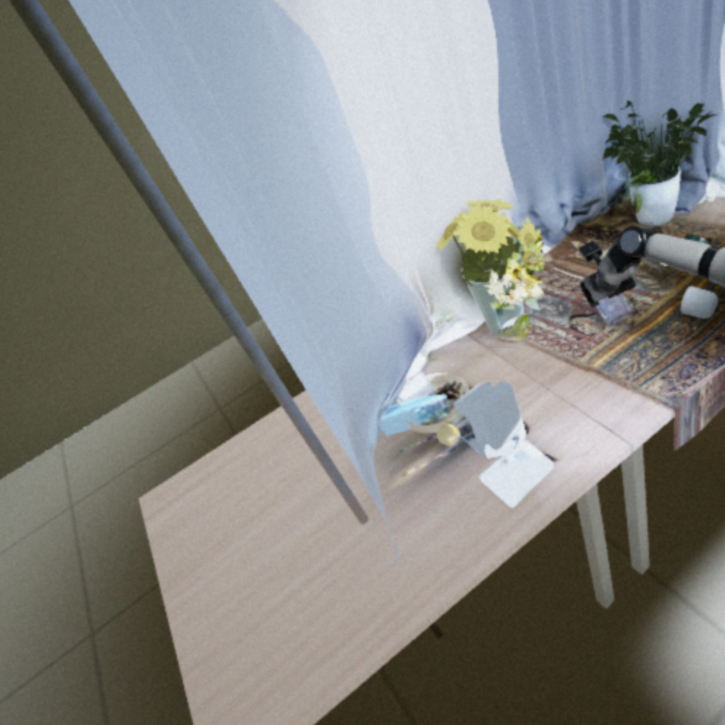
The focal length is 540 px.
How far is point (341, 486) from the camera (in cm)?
108.0
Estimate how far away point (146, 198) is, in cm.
63.8
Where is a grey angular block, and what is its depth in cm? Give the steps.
Pixel: (486, 402)
Edge pixels: (475, 386), (501, 447)
Span in the image = √((501 - 475)² + (447 - 386)²) = 66 px
Actual span ≈ 14.6 cm
Distance from the camera = focal length · actual span / span in the image = 540 · 14.6 / 66 = 119.5 cm
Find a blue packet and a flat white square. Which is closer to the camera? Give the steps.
Blue packet: pixel (398, 421), depth ≈ 132.9 cm
Flat white square: pixel (518, 458), depth ≈ 118.6 cm
Compare the depths: 118.6 < 132.9
Closer: flat white square
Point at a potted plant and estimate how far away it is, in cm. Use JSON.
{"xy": [661, 200], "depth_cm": 164.0}
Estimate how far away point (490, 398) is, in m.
1.127
